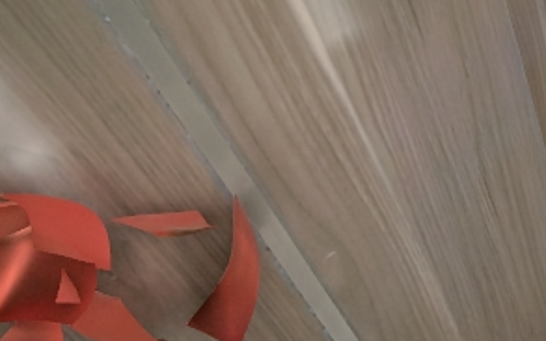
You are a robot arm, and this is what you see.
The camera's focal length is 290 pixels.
Query: please estimate depth for the spot at pixel column 90, row 62
Report lengths in cm. Return JSON.
Result: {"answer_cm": 13.2}
Query: Work out how far the spot at pixel column 489, row 157 is from the camera's viewpoint. Report lengths in cm. Return JSON.
Result: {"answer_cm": 31.5}
Query: Which is closest to the camera between the red ribbon at column 36, row 235 and the spot at pixel column 168, row 2? Return JSON.
Result: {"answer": "red ribbon at column 36, row 235"}
Query: How long would a straight line from the spot at pixel column 502, row 338 to the red ribbon at column 36, row 235 be? Report lengths in cm. Return JSON.
Result: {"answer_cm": 44.9}
Query: Distance to the spot at pixel column 543, row 151 exceeds distance to the spot at pixel column 477, row 49 by how much? Report lengths in cm. Return JSON.
Result: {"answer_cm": 7.3}
Query: Work out how much farther the spot at pixel column 502, row 338 lies from the camera than the spot at pixel column 60, row 41 does. Report lengths in cm. Return JSON.
Result: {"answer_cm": 26.2}
